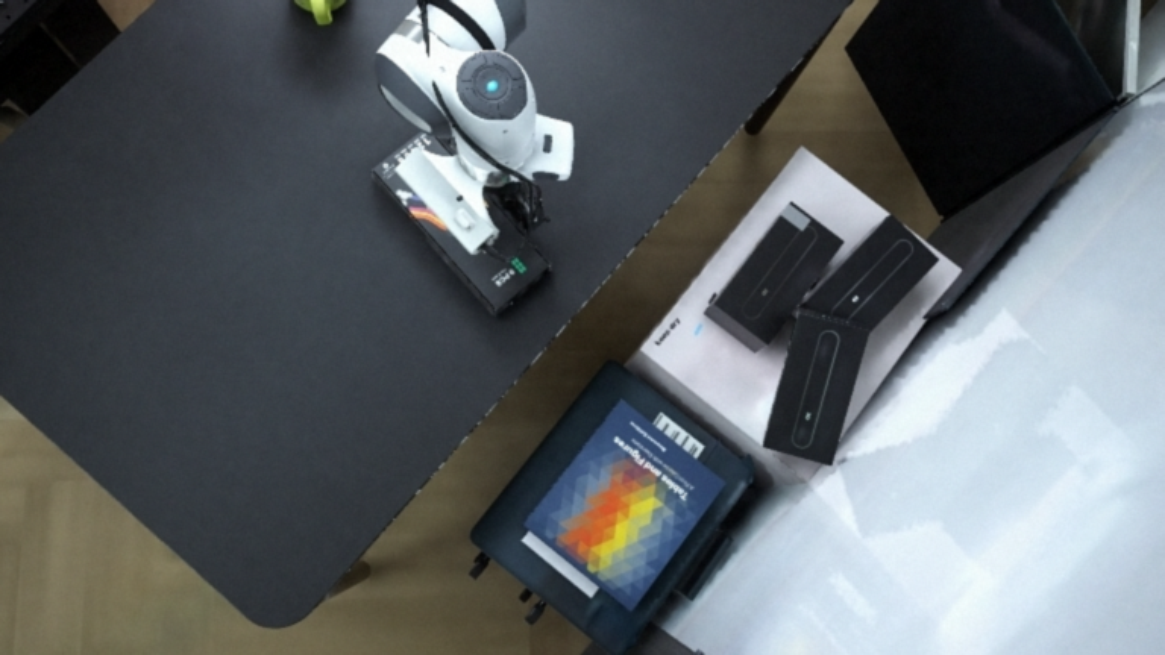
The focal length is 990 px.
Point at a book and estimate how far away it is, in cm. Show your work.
Location: (654, 485)
Edge pixels: (576, 568), (675, 442)
Span in pixels = sqrt((675 - 576)^2 + (568 - 442)^2) = 160 px
Real span: about 23.7 cm
Depth = focal length * real span / span in pixels = 990 * 23.7 / 160 = 146.6 cm
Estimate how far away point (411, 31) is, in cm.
99.8
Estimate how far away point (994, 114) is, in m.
1.84
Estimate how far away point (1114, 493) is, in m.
0.70
